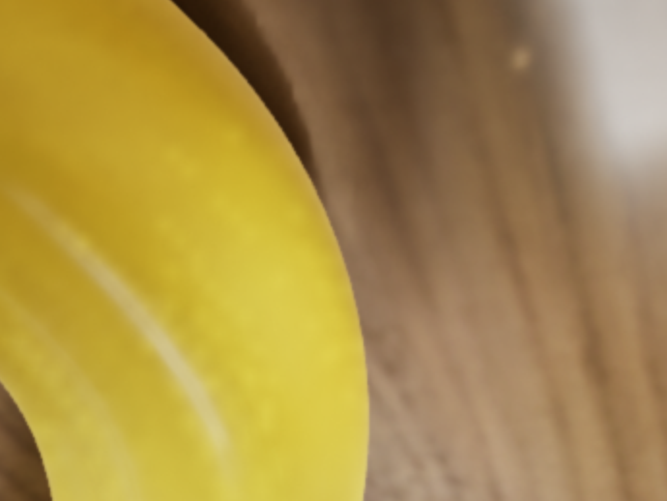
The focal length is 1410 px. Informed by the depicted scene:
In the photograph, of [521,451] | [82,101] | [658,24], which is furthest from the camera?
[521,451]

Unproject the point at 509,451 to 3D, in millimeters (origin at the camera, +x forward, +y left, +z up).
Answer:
(182, -23, -26)

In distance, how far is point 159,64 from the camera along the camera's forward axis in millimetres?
114

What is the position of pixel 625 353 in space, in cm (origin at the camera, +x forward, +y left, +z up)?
(17.0, -3.5, -1.2)

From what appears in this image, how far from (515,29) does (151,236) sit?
4.5 cm

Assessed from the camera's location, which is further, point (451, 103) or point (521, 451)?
point (521, 451)

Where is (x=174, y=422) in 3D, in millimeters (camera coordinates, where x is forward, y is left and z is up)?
(124, 14, -15)

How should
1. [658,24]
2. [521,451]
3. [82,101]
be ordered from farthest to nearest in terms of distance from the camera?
1. [521,451]
2. [658,24]
3. [82,101]

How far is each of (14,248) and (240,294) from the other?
2.0 centimetres

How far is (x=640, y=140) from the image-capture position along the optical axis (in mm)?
147

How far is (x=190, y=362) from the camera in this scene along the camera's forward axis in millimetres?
121

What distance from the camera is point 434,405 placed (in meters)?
0.17

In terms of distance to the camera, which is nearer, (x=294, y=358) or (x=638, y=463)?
(x=294, y=358)

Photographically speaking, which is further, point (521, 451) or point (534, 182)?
point (521, 451)

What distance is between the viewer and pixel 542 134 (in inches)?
5.76

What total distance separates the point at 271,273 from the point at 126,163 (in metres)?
0.02

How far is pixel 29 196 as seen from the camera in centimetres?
10.9

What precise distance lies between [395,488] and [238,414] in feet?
0.21

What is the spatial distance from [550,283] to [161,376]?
57 mm

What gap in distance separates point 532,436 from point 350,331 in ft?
0.18

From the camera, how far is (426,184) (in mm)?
150

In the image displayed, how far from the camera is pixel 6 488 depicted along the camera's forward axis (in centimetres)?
18.3

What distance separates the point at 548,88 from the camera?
14.2cm
